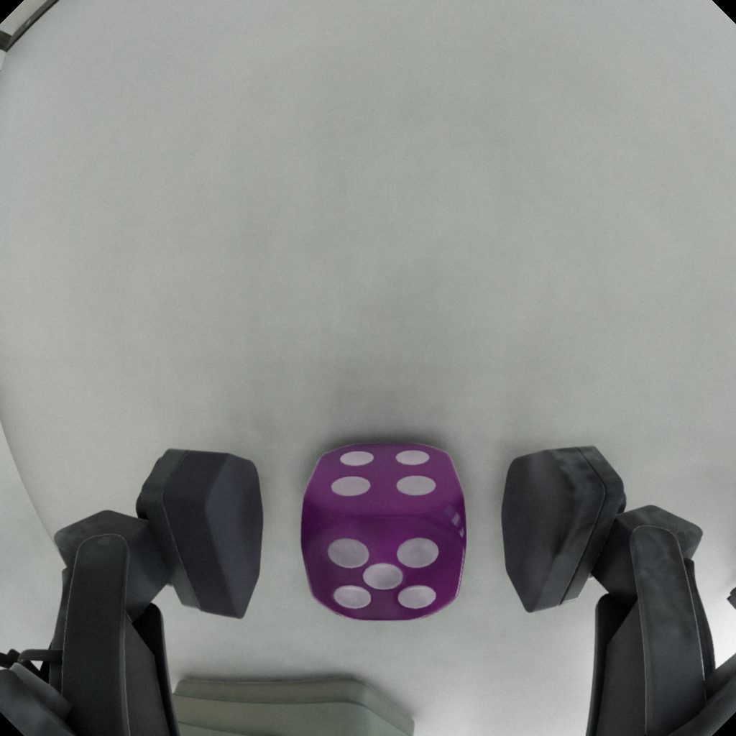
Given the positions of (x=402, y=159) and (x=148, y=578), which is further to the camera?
(x=402, y=159)

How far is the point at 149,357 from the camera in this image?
0.328ft

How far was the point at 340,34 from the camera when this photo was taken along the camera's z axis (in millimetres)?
76

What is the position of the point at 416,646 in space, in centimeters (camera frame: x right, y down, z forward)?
(2.1, 12.3, 11.8)

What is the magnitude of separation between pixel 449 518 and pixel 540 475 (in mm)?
23

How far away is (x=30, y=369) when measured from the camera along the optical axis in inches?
4.19

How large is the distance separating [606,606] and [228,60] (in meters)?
0.186

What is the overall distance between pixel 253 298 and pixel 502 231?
0.073 m

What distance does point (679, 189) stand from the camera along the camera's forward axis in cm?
7.6

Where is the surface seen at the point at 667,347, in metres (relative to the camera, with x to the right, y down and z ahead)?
(0.102, -0.007, 0.087)

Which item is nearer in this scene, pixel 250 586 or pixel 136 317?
pixel 250 586

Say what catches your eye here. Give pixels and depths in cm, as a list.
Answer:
- purple die (382, 571): 6.6 cm

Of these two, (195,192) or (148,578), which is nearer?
(148,578)

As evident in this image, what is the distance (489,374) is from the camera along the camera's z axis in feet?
0.308

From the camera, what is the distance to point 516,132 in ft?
0.261

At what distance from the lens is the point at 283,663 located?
0.127 metres

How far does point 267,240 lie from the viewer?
9.1 cm

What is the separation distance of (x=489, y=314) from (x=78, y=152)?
6.65 inches
